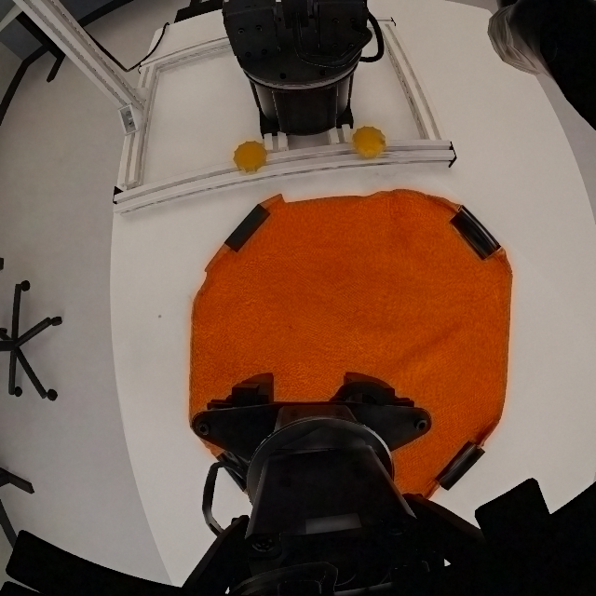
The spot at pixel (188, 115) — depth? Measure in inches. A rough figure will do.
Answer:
Approx. 11 in
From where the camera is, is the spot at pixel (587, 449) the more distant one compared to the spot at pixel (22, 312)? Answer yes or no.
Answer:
No
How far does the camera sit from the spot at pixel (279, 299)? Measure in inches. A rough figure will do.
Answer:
Approx. 10 in
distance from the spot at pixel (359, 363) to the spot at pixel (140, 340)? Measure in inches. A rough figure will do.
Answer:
Approx. 8 in
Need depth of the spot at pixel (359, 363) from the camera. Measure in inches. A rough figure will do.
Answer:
Approx. 9 in
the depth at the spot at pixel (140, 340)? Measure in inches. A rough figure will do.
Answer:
Approx. 10 in
